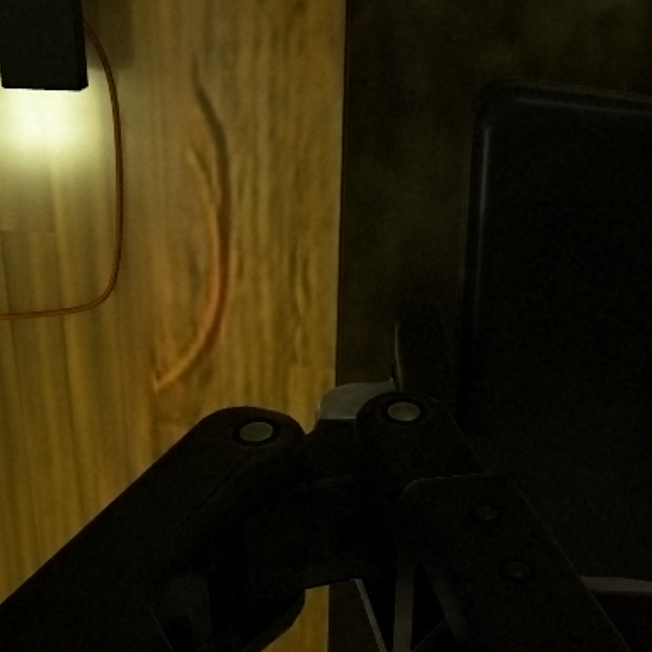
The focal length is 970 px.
point (611, 43) depth from viewpoint: 16.3 centimetres
point (601, 600) compared to point (453, 91), nearer: point (601, 600)
closest to lens, point (234, 121) or point (504, 589): point (504, 589)
measured distance point (453, 91) to point (504, 589): 10.6 centimetres
